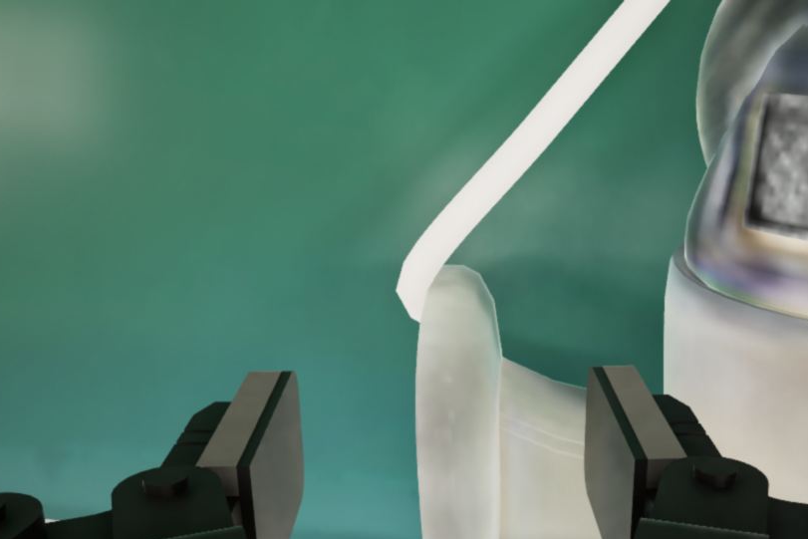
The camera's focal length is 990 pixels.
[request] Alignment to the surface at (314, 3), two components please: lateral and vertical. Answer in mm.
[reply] Left: 28 millimeters; up: 63 millimeters
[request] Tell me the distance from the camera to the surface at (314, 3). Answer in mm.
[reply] 221 millimeters
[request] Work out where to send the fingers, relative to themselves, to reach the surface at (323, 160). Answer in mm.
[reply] Left: 28 millimeters; up: 29 millimeters; forward: 94 millimeters
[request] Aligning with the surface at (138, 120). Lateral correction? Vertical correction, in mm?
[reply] Left: 69 millimeters; up: 38 millimeters
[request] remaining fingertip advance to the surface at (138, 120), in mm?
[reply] 95 millimeters
